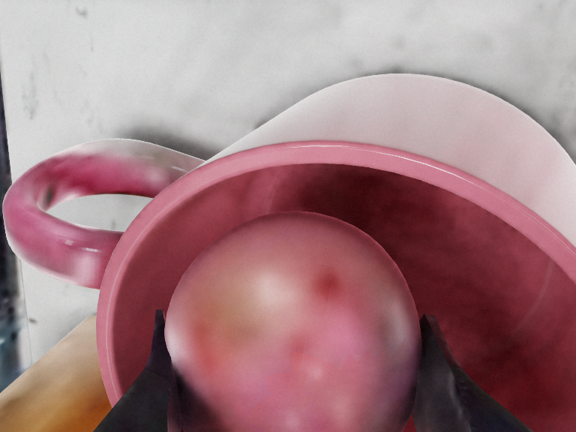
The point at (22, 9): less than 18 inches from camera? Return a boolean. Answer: True
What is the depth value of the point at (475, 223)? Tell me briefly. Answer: Somewhere near 7.5 inches.
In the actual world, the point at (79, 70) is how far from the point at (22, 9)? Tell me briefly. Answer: approx 1.0 inches
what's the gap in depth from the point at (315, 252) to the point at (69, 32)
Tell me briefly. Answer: Depth difference is 3.5 inches.
